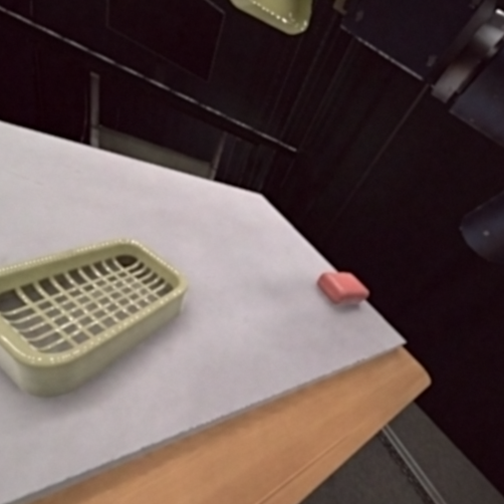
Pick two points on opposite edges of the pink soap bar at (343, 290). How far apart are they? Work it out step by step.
True size ≈ 7.6 cm
Endpoints: (325, 272), (357, 303)
Size in pixels = sqrt((357 - 325)^2 + (303 - 272)^2) = 45 px
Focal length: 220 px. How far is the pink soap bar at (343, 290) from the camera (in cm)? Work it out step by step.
Depth = focal length * true size / size in pixels = 220 * 7.6 / 45 = 37.2 cm
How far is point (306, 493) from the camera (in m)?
0.165
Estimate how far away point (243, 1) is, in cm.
16.9
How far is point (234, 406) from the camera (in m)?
0.171
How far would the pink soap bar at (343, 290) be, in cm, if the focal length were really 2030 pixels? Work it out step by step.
Depth = focal length * true size / size in pixels = 2030 * 7.6 / 45 = 342.8 cm
